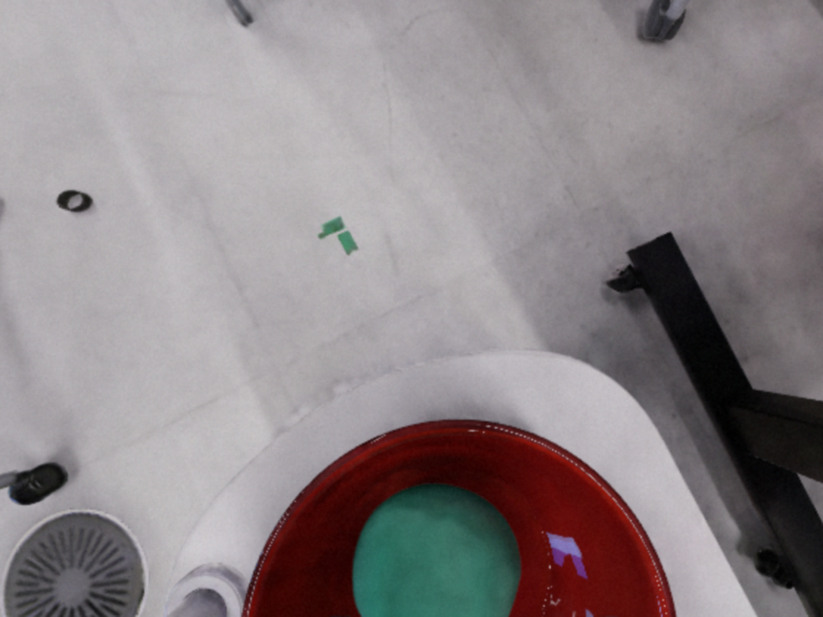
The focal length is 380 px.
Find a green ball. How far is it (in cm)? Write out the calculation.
Position in the image: (410, 566)
Edge pixels: (353, 553), (516, 593)
Apparent size = √((516 − 353)² + (593 − 553)²) = 168 px
Physical size ≈ 6.4 cm
Distance = focal length × physical size / apparent size = 380 × 6.4 / 168 = 14.5 cm
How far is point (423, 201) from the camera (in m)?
0.687
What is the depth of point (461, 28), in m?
0.725
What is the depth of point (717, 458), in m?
0.633
